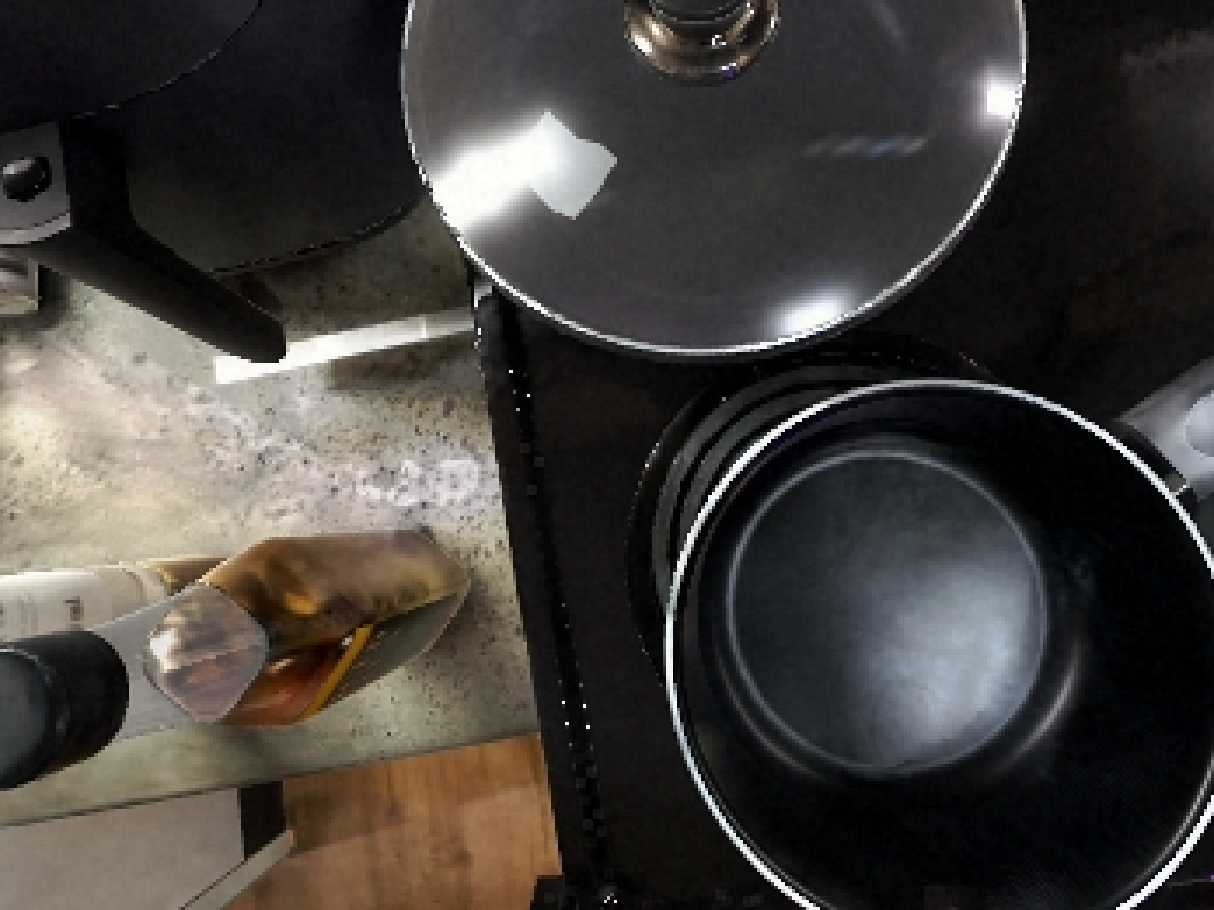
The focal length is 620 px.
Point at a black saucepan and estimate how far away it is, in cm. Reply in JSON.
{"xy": [1020, 597], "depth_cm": 28.9}
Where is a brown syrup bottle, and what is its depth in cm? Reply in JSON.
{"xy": [315, 629], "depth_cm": 24.3}
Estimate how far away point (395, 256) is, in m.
0.40
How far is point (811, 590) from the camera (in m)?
0.30
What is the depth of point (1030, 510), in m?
0.29
